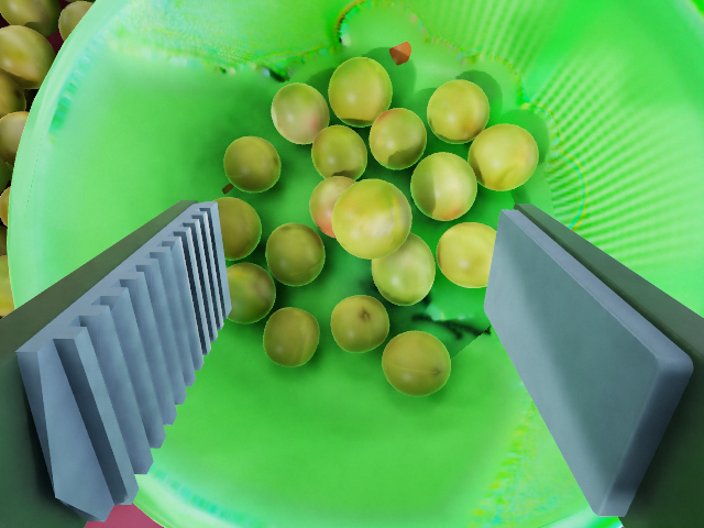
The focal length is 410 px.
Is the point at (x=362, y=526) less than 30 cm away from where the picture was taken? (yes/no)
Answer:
yes
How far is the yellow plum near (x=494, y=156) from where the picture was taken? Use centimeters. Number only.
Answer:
20.4
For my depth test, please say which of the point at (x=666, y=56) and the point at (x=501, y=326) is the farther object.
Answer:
point at (x=666, y=56)
